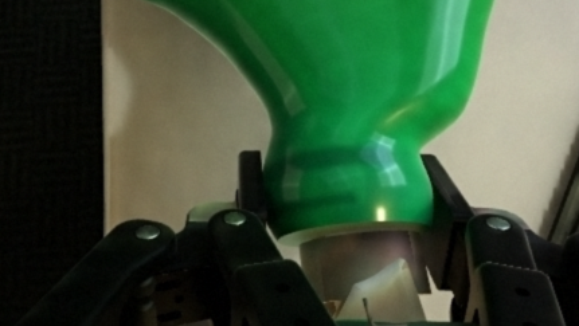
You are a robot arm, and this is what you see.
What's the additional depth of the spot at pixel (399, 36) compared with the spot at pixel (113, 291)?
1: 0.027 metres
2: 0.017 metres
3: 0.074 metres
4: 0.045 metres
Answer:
4
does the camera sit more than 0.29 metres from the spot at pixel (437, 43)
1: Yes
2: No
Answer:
2
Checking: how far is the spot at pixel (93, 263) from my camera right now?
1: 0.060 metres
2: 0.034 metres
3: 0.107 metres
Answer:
3
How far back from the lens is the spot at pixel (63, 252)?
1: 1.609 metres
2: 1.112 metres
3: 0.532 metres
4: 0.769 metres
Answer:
2
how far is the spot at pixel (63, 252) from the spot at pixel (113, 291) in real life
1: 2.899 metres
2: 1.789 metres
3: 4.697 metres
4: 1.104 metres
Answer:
4
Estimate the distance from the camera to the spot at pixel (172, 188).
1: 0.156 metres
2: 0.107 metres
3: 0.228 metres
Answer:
3
